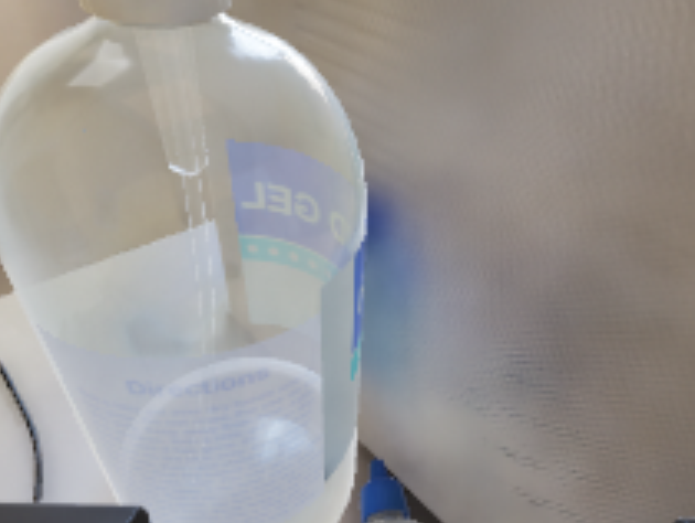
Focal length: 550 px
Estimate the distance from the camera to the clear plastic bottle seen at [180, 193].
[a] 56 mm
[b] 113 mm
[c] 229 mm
[b] 113 mm
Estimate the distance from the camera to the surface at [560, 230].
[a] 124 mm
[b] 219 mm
[a] 124 mm
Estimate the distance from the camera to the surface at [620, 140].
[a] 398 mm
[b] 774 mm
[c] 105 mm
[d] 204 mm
[c] 105 mm
